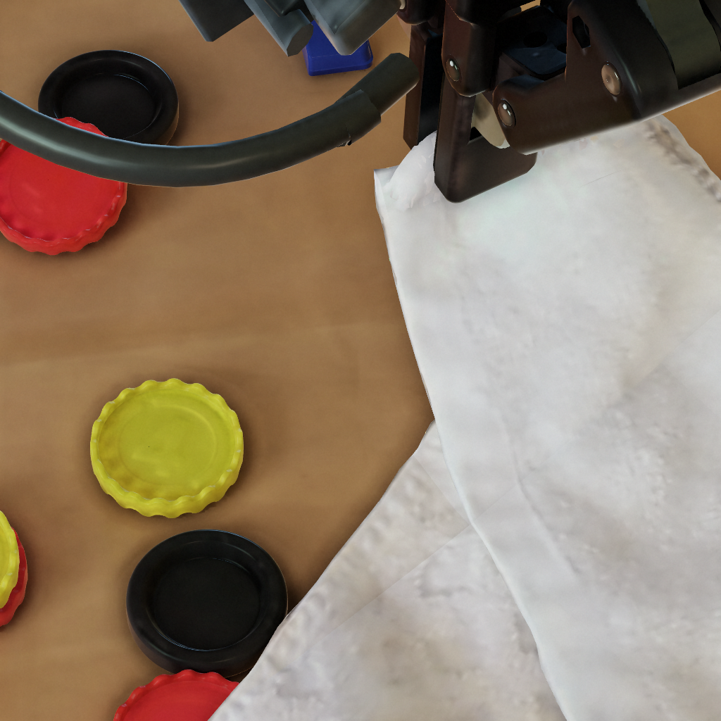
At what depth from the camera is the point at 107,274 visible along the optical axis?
555 mm

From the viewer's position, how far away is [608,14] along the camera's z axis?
0.42 meters

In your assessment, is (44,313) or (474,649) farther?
(44,313)

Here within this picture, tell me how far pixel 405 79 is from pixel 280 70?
0.29 meters

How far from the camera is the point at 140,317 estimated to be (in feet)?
1.80

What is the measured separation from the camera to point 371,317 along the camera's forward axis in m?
0.55

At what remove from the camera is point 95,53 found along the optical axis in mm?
584

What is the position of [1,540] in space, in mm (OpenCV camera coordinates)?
(-71, 36, 502)

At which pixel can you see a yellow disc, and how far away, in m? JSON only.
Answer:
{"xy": [140, 440], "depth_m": 0.524}

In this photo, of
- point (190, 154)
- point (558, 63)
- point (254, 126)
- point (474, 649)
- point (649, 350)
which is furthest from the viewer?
point (254, 126)

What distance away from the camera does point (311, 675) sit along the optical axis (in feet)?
1.61

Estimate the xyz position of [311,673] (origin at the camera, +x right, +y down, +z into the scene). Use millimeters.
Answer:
(-9, 61, 492)

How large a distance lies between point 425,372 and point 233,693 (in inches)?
3.13

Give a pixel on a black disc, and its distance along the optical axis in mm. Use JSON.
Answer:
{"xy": [222, 599], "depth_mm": 503}

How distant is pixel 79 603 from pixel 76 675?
1.6 cm

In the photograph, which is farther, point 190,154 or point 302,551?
point 302,551

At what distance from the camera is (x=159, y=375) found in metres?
0.54

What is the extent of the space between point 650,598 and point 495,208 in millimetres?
87

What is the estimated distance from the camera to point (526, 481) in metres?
0.52
